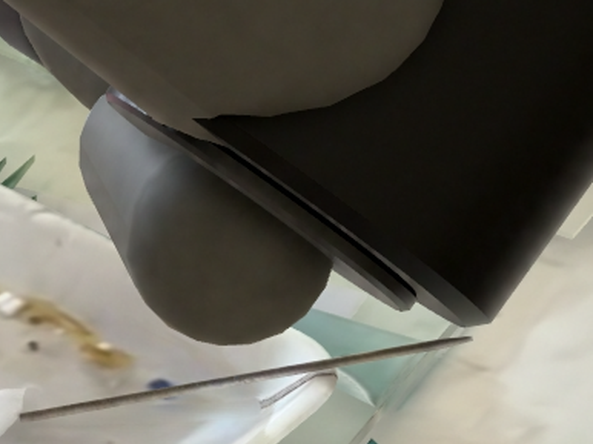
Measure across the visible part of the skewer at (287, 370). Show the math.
Real span ≈ 12.8 cm
Opposite edges: (20, 418), (472, 338)
Span in the image = √((472 − 20)² + (418 − 338)²) = 459 px
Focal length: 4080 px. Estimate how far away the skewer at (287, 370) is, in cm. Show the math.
Depth = focal length × real span ÷ span in the image = 4080 × 12.8 ÷ 459 = 113.8 cm
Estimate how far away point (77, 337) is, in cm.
117.9
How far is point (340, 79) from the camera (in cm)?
64.3
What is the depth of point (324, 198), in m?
0.65
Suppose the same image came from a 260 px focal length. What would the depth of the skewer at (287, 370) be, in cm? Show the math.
Depth = focal length × real span ÷ span in the image = 260 × 12.8 ÷ 459 = 7.3 cm
